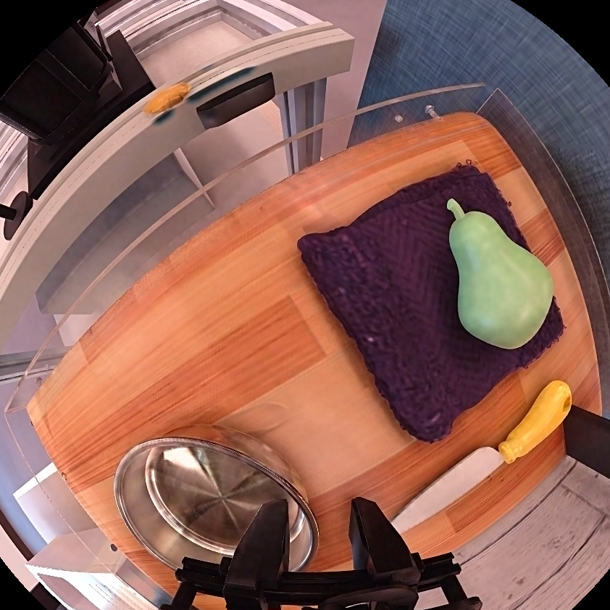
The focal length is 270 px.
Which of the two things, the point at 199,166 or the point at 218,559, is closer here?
the point at 218,559

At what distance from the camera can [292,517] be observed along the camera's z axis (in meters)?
0.10

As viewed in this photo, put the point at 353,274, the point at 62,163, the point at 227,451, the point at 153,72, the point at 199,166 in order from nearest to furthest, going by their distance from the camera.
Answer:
the point at 227,451 → the point at 353,274 → the point at 62,163 → the point at 153,72 → the point at 199,166

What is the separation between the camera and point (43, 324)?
2.087 feet

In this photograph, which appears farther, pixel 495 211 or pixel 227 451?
pixel 495 211

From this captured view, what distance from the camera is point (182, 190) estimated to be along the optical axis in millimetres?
338

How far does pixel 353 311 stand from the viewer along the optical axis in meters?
0.10

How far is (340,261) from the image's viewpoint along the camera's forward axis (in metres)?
0.10

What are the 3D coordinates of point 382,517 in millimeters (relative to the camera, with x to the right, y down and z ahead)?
(30, 81, 76)

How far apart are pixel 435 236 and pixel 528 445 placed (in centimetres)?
12.1

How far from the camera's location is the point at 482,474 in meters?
0.10

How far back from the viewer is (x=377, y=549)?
0.06m

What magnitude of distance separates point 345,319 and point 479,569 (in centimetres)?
17.8

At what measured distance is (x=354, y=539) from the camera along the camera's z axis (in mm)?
76

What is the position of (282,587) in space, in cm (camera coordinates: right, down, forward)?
(-0.8, 8.7, 4.8)

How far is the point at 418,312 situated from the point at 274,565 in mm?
107

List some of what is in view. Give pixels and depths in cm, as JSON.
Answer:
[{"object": "green toy pear", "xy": [487, 292], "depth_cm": 7.2}, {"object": "knife", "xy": [549, 408], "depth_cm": 9.1}]

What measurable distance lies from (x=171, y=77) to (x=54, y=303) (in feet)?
1.28
